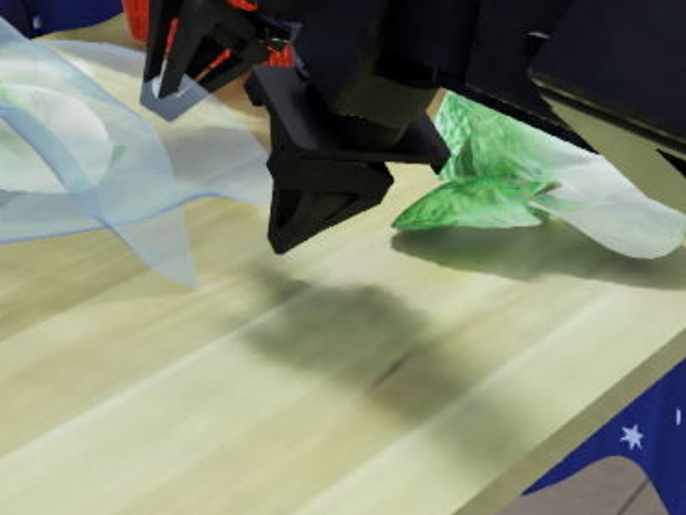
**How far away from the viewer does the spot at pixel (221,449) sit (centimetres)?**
90.9 centimetres

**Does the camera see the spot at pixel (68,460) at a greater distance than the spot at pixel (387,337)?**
No

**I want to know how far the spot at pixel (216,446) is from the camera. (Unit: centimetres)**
91.2 centimetres

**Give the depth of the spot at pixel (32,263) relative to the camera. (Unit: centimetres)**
108.9 centimetres

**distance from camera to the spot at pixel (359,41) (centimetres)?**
95.9 centimetres

